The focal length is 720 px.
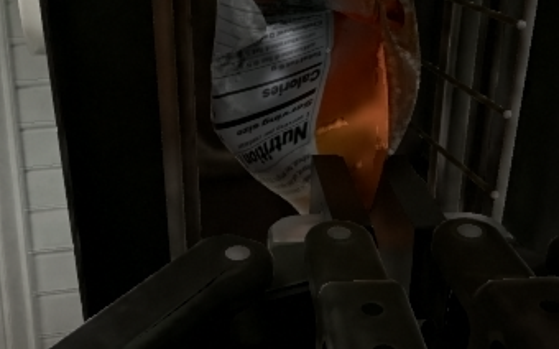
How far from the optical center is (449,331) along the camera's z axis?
128 millimetres

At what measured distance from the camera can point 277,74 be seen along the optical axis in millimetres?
191

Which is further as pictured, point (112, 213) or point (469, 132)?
point (469, 132)

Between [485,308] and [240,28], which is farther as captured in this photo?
[240,28]

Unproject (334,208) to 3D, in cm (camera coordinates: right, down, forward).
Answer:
(1.1, 0.7, 14.1)

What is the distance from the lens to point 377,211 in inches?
6.56

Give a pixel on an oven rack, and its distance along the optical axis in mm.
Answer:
(502, 180), 205 mm

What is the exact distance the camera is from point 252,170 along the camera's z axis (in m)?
0.199

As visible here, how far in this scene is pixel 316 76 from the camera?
0.602ft

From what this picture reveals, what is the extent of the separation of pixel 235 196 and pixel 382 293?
28.5 cm

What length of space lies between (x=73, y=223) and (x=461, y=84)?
120 mm

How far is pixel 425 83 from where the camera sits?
404 millimetres

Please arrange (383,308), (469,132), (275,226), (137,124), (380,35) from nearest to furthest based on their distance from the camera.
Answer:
(383,308) → (275,226) → (380,35) → (137,124) → (469,132)

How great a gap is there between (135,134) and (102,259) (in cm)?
4.0

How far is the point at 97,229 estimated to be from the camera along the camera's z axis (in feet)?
0.654

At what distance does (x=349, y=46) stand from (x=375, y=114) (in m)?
0.024

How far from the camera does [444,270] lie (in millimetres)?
122

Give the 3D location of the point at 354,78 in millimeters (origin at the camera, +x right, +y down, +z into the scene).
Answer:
(17, -22, 170)
